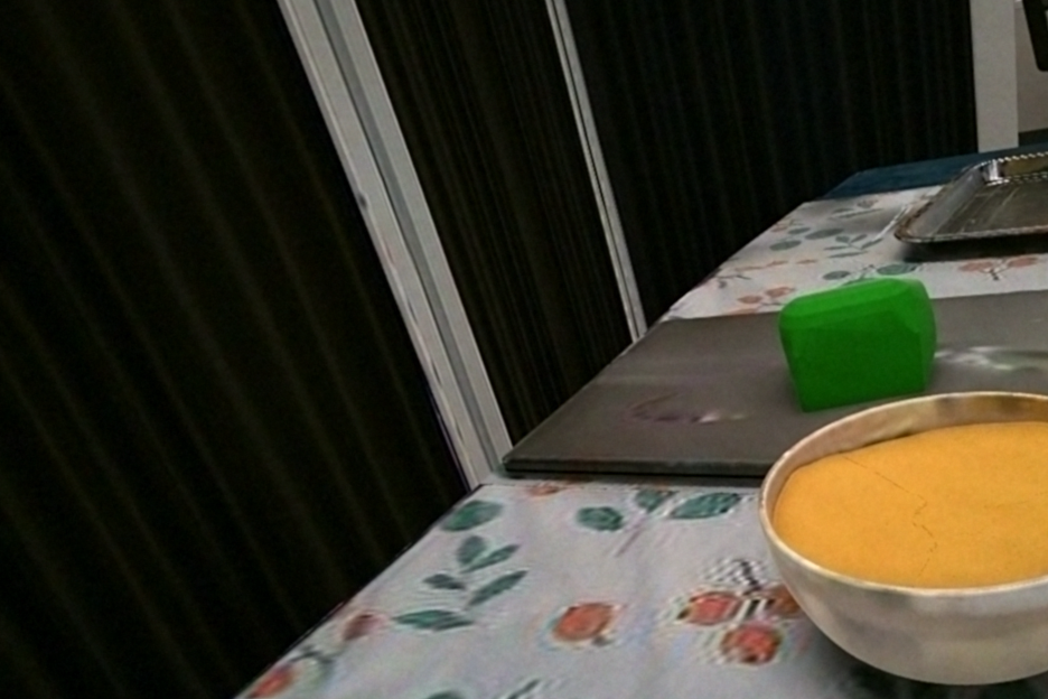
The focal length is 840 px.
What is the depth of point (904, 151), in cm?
113.5
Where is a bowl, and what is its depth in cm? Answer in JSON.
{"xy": [945, 626], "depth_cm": 21.8}
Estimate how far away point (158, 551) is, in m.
0.486
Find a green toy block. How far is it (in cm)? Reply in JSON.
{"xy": [824, 357], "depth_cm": 41.2}
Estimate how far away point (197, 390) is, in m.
0.492
